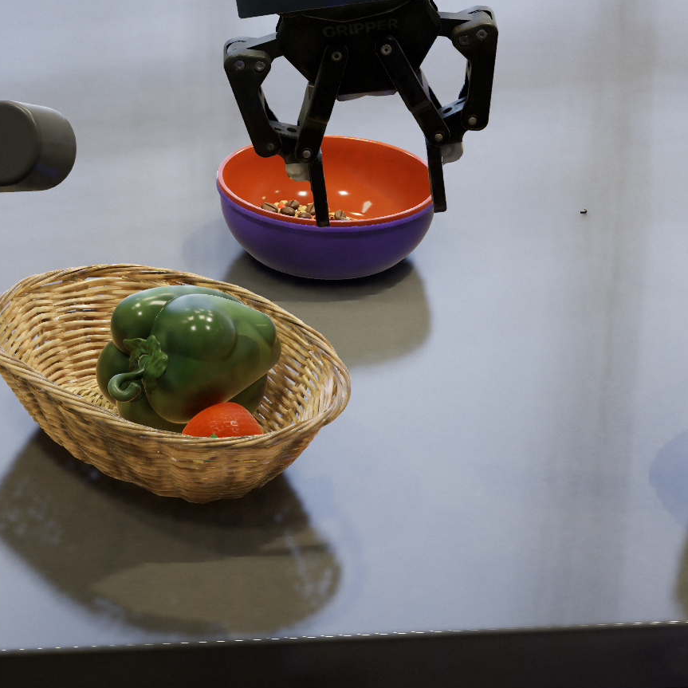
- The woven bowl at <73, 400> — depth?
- 1.57 m.
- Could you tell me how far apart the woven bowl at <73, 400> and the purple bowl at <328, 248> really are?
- 0.30 m.
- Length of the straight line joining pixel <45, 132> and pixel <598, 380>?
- 0.74 m.
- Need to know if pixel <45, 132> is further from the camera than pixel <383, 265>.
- No.
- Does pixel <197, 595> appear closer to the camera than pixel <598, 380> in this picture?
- Yes.
